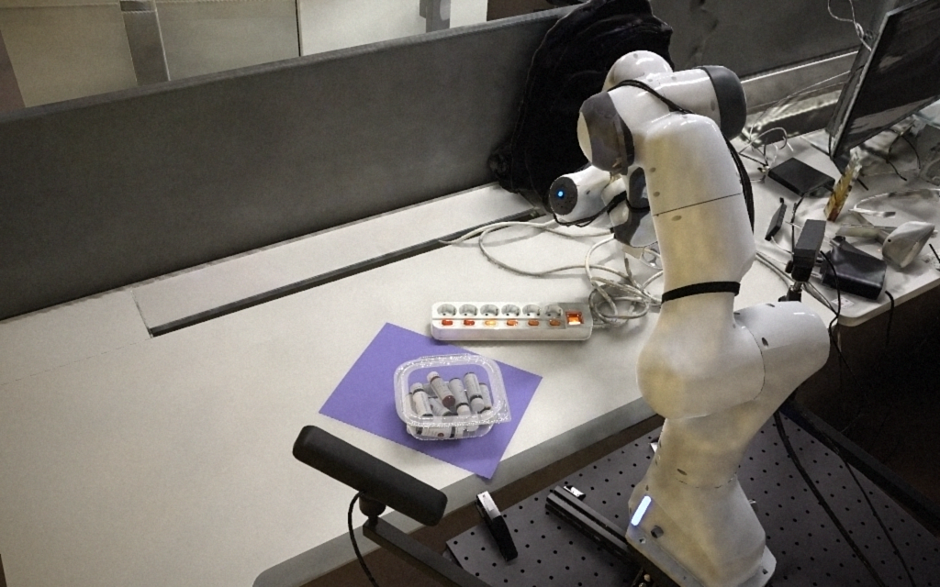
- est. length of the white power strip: 34 cm.
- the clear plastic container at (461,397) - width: 19 cm.
